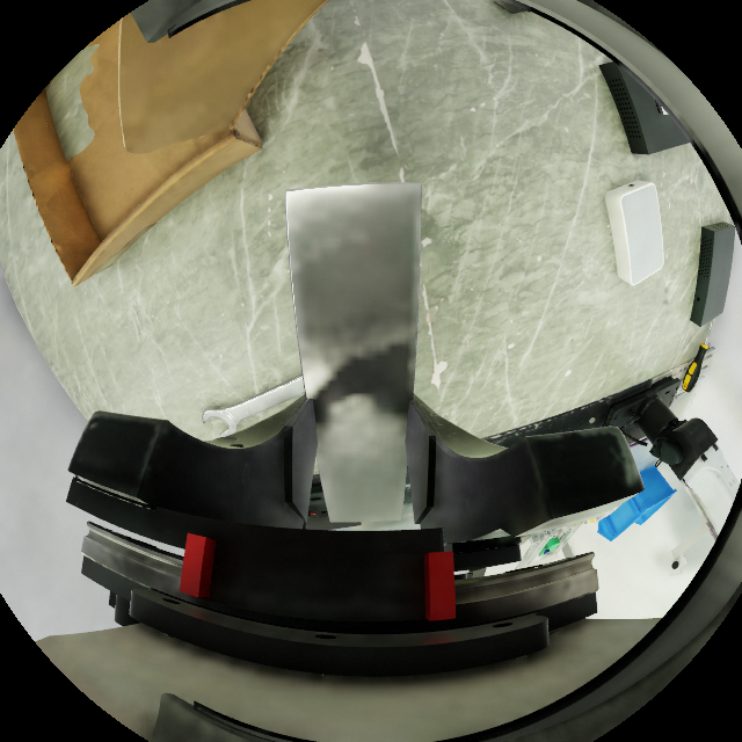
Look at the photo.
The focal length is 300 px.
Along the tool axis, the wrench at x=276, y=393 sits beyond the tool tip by 0.080 m.
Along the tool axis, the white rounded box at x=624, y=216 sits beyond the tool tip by 0.147 m.
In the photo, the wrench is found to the left of the gripper.
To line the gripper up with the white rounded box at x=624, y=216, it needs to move 0.245 m to the right.
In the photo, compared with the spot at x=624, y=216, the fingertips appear lower.
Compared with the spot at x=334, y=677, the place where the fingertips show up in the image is higher.
